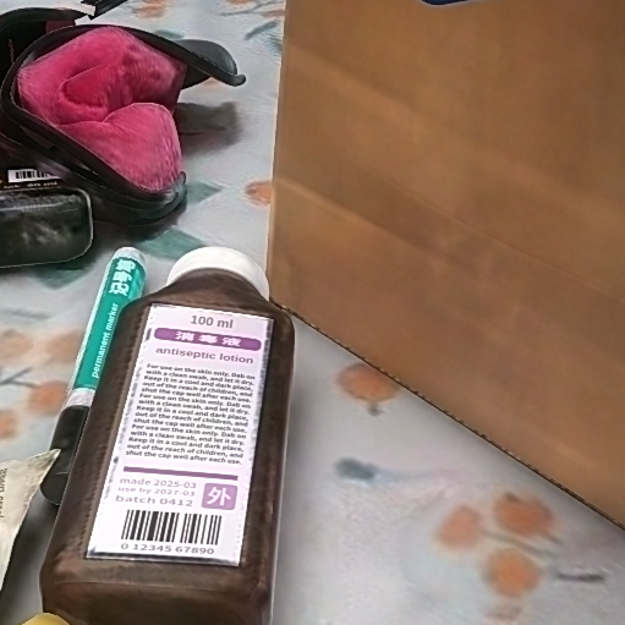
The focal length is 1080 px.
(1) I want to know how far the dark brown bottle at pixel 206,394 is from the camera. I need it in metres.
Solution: 0.328 m
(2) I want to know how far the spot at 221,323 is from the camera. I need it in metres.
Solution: 0.358 m
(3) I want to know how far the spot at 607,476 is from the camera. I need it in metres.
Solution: 0.344 m
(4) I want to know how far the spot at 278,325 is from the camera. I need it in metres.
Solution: 0.360 m
